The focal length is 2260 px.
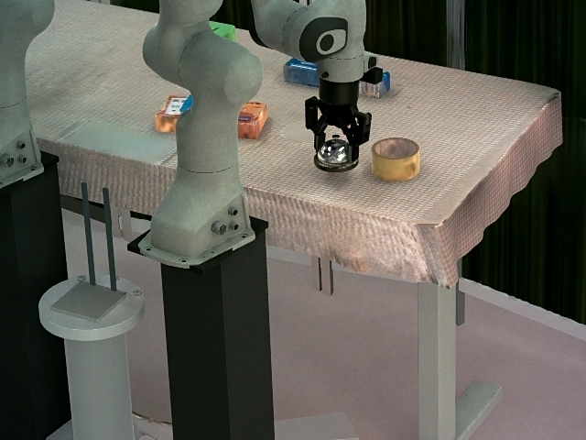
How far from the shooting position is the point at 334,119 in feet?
13.907

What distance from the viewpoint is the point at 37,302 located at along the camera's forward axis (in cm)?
448.5

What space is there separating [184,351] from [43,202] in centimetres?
44.3

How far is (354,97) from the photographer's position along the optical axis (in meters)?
4.205

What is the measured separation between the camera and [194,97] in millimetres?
3950

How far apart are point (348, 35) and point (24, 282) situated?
0.837m

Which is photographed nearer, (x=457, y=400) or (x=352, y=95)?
(x=352, y=95)

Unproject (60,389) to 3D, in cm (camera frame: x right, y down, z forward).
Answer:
(-47.6, 34.6, 462.9)

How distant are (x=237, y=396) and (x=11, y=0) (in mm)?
848

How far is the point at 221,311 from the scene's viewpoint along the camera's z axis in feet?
13.530

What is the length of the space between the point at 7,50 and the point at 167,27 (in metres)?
0.444

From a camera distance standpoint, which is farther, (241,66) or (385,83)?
(385,83)

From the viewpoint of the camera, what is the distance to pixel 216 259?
4.029 m

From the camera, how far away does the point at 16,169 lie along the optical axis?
4336mm

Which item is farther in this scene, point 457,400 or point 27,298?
point 457,400

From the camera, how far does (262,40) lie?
13.611 feet

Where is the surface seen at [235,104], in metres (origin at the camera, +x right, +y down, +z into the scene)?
(-0.099, -0.200, 3.921)
